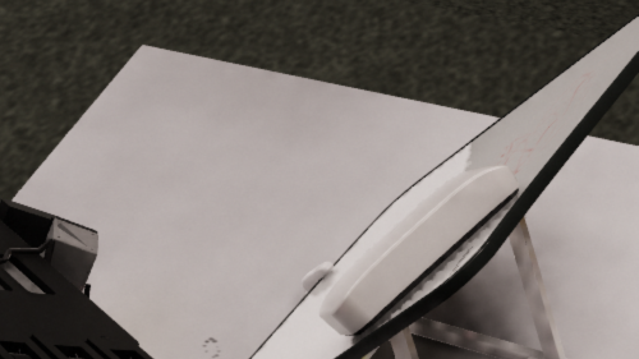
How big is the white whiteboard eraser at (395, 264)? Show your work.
Real size ≈ 12.7 cm
Opposite edges: (328, 325), (505, 166)
Apparent size = √((505 − 328)² + (325 − 166)²) = 238 px
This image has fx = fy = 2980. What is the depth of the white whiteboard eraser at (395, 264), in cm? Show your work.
Distance = focal length × real size ÷ apparent size = 2980 × 12.7 ÷ 238 = 159.0 cm
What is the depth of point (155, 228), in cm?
202.3
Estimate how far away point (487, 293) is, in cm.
196.4
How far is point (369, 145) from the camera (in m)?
2.121
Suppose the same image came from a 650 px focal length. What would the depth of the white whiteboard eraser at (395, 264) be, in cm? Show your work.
Distance = focal length × real size ÷ apparent size = 650 × 12.7 ÷ 238 = 34.7 cm
